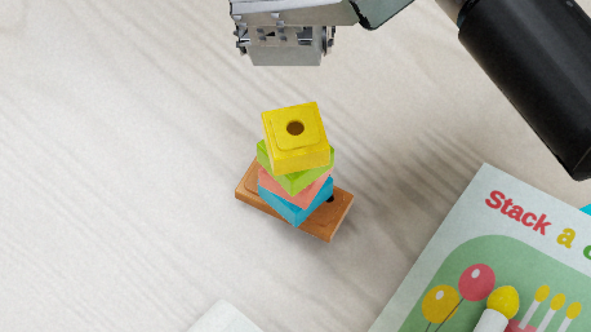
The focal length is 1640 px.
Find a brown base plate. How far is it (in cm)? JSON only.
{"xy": [320, 226], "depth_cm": 95.9}
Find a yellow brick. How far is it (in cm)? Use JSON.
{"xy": [287, 129], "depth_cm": 90.5}
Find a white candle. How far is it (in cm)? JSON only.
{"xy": [487, 324], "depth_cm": 91.0}
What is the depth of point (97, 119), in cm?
101.9
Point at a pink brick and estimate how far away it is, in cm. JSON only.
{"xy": [305, 197], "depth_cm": 92.9}
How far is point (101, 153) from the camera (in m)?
1.01
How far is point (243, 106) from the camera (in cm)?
101.7
